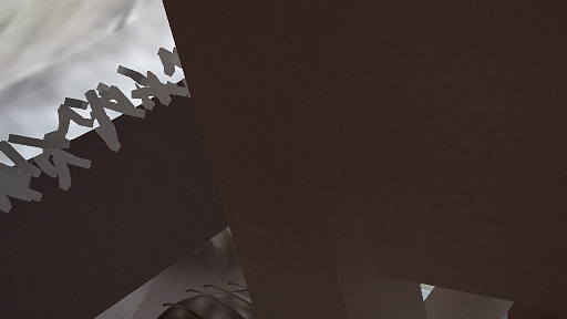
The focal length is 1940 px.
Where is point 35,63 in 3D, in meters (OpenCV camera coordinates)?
(-0.097, -0.037, 0.759)

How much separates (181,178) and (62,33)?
78mm

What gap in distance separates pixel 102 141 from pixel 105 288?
0.065 meters

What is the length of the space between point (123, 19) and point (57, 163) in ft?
0.228

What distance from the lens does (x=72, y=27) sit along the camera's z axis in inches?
30.62

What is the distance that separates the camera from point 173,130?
2.580 feet

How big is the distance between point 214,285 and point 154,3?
0.332 meters

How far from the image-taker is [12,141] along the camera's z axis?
2.379ft

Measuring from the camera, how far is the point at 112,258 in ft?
2.581

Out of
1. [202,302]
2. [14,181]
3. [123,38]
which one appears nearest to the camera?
[14,181]

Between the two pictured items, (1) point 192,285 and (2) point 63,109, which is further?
(1) point 192,285

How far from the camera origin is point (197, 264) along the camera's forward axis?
1062 millimetres

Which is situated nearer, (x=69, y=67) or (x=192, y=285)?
(x=69, y=67)

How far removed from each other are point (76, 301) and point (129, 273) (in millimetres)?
26

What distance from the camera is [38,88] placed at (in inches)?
29.34

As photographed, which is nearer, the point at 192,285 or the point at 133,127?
the point at 133,127

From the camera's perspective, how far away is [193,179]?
0.802 metres

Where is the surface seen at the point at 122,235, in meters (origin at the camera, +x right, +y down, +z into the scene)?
(-0.065, 0.031, 0.786)

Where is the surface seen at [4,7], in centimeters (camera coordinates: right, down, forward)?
(-11.6, -6.3, 80.6)

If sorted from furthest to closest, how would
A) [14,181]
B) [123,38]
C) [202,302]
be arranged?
1. [202,302]
2. [123,38]
3. [14,181]

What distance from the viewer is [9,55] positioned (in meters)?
0.768

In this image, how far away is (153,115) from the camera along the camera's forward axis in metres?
0.777

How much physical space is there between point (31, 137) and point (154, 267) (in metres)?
0.104
